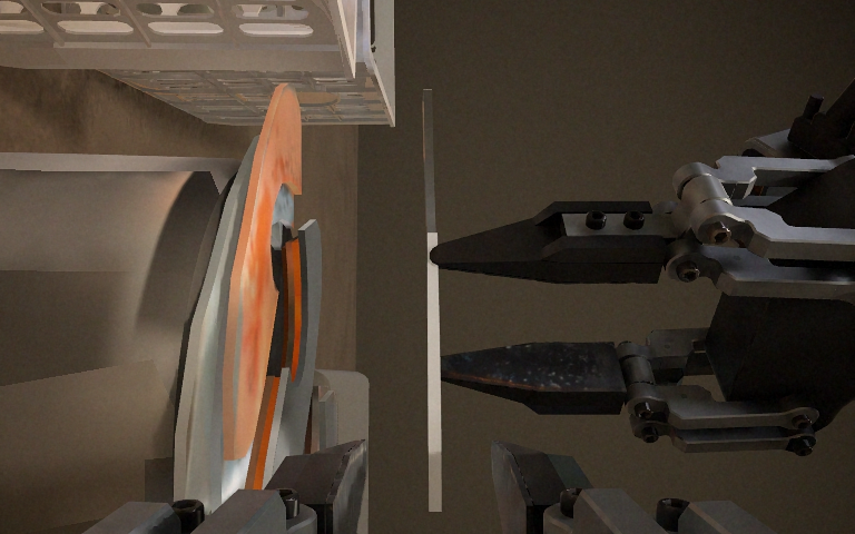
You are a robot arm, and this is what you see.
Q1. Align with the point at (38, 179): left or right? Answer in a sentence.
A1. In the photo, the point at (38, 179) is found to the left of the gripper.

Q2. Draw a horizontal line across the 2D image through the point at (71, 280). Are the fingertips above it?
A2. No.

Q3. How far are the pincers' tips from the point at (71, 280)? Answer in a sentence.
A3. Right now, the point at (71, 280) is 11.3 cm from the gripper tips.

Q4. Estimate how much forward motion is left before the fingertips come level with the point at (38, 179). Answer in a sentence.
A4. Only counting the approach direction, the point at (38, 179) is forward of the fingertip plane by 6.4 cm.

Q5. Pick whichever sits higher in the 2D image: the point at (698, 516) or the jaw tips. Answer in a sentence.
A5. In the 2D image, the jaw tips appear higher than the point at (698, 516).

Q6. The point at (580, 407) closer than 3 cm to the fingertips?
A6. no

